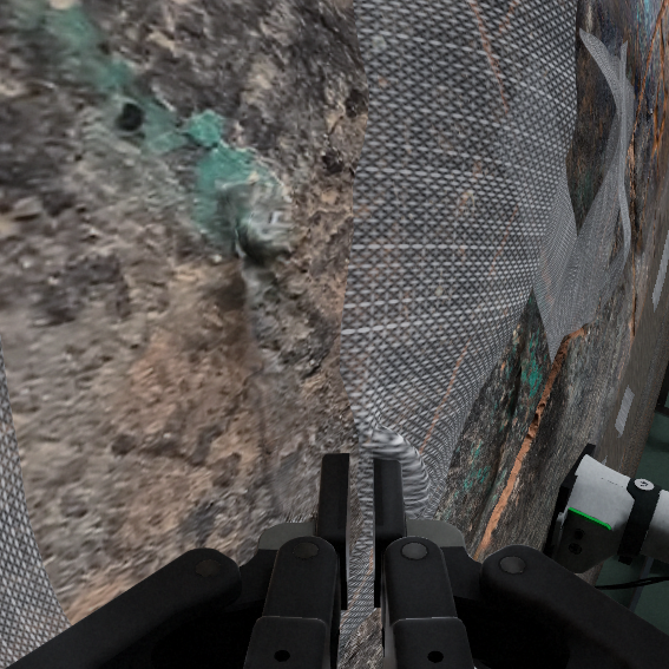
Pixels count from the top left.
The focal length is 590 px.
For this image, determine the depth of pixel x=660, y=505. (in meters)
Depth: 0.777 meters.
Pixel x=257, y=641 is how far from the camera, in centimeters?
Somewhere near 8.1 centimeters.
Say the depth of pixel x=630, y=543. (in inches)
30.9 inches.
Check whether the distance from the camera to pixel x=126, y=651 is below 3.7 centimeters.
No
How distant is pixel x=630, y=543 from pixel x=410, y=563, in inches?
33.7 inches or so.
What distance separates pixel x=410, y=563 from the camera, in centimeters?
Pixel x=410, y=563 sits about 10.3 centimeters away.
